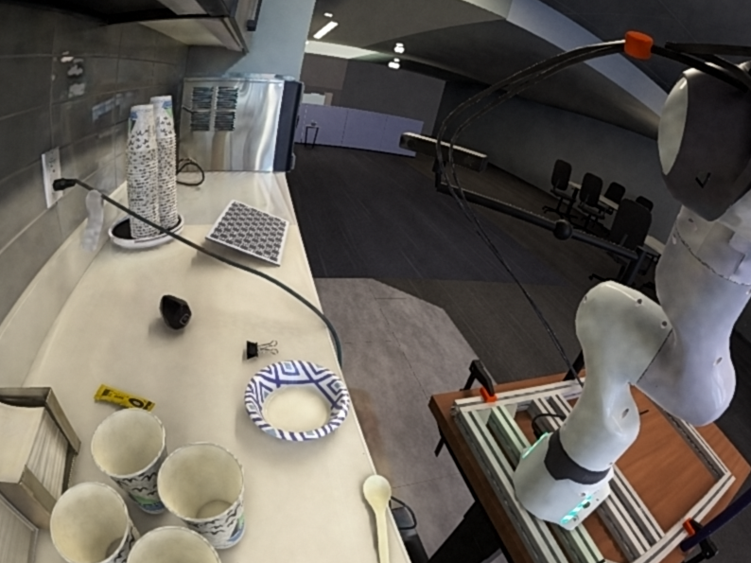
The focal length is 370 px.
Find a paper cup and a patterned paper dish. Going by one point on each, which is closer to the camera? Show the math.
Paper cup: pixel (128, 448), depth ≈ 33.3 cm
Patterned paper dish: pixel (304, 395), depth ≈ 55.4 cm
Depths: 33.3 < 55.4
Closer to the camera: paper cup
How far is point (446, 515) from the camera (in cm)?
133.0
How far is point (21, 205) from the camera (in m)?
0.364
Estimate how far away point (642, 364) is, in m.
0.384
